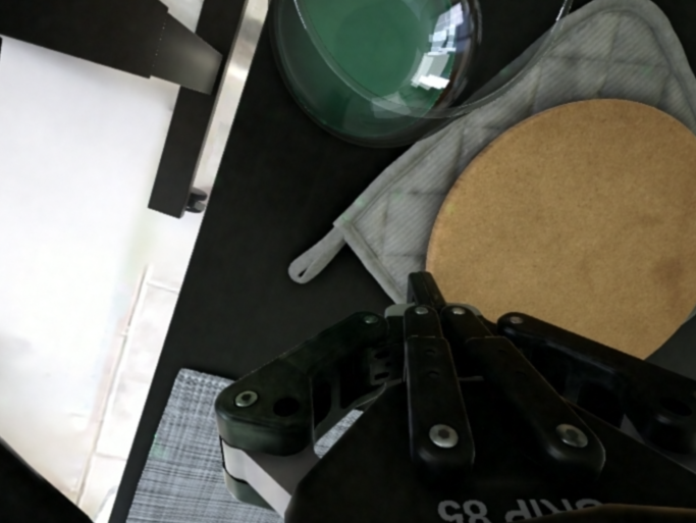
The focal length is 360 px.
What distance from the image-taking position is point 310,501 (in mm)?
65

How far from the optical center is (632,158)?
189 mm

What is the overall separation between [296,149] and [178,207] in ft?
2.328

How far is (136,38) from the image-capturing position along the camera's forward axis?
1.296ft

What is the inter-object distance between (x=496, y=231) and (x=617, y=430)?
0.133 meters

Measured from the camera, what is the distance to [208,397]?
240 mm

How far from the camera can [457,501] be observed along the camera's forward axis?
6.5 cm

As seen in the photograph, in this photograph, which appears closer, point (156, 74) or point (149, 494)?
point (149, 494)

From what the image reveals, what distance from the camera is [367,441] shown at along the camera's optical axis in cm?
7.7

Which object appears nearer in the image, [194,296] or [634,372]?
[634,372]

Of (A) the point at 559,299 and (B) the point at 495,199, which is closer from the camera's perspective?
(B) the point at 495,199

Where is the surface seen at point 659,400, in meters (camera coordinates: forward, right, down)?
(0.084, 0.075, 0.033)

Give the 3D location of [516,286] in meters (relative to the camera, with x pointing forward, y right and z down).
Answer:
(0.210, 0.100, 0.015)

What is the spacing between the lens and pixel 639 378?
0.298 ft

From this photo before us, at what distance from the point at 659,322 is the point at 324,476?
258 mm

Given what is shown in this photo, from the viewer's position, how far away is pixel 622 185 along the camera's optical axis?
0.194 metres

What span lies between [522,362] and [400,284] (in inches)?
4.93

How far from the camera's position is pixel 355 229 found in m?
0.202

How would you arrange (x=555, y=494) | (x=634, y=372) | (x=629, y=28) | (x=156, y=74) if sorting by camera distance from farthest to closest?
(x=156, y=74) > (x=629, y=28) > (x=634, y=372) > (x=555, y=494)

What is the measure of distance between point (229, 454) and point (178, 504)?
244 millimetres

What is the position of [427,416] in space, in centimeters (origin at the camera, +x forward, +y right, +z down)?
(7.4, 1.6, 3.2)

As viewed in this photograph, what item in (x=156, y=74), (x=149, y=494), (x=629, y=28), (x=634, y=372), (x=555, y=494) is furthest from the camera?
(x=156, y=74)

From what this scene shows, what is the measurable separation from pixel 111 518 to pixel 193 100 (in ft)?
2.326
